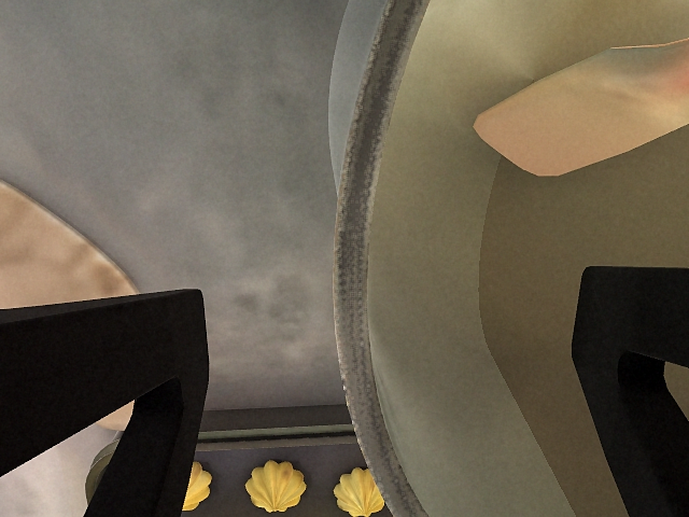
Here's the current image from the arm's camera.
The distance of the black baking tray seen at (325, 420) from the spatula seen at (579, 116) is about 20.6 cm.
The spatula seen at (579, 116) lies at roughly 24.5 cm from the camera.
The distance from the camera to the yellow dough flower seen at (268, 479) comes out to 35.6 cm.
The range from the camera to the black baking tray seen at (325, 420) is 34.7 cm.
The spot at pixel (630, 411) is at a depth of 7.3 cm.
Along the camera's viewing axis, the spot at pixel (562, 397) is 24.0 cm out.
